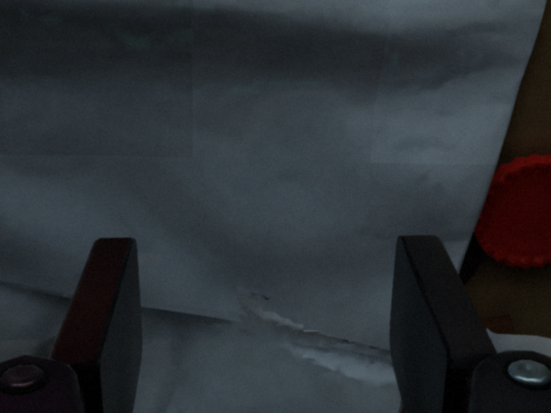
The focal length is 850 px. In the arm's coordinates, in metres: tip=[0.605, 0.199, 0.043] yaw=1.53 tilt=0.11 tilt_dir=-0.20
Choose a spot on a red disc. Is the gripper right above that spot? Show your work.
Red disc: pixel (530, 217)
Spot straight below the gripper: (265, 106)
Gap right in the image ≈ 0.070 m
Gap up in the image ≈ -0.032 m
Image right, in the arm's axes = (cos(yaw), sin(yaw)) = (cos(1.53), sin(1.53)) = (0.041, 0.999)
Image up, in the arm's axes = (-sin(yaw), cos(yaw)) = (-0.999, 0.041)
Move = gap right * image right + gap up * image up = 0.070 * (0.041, 0.999) + (-0.032) * (-0.999, 0.041) = (0.035, 0.069) m
Goal = tip + move = (0.605, 0.199) + (0.035, 0.069) = (0.640, 0.268) m
Length of the move = sqrt(0.035^2 + 0.069^2) = 0.077 m
Lined up (within 0.02 m)? 0.077 >= 0.02, so no
